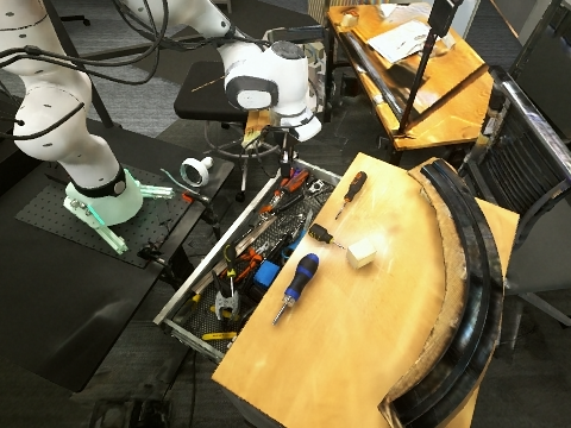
Give the depth of the surface at (531, 389) relative to the camera. Round it. Answer: About 1.44 metres.
In this picture, how far from the camera is the black curved track at (443, 392)? Round it. Answer: About 0.60 metres.
Does the dark chair at (503, 146) lie beyond 2.5 metres of the camera? Reply YES or NO. Answer: NO.
If I'm looking through this camera, how far away is the cream block at (356, 256)? Round it. Answer: About 0.78 metres.
Would you say the drawer at (180, 297) lies more than 0.6 metres from where the camera is? Reply YES or NO. Answer: YES.
Depth reading at the surface at (167, 235)? Round it. Answer: About 1.03 metres.
Find the real distance, not the image one, between the black curved track at (443, 392) and the drawer at (180, 297). Round it. Answer: About 0.59 metres.
depth from camera for the surface at (364, 148)
Round it. Answer: About 2.31 metres.
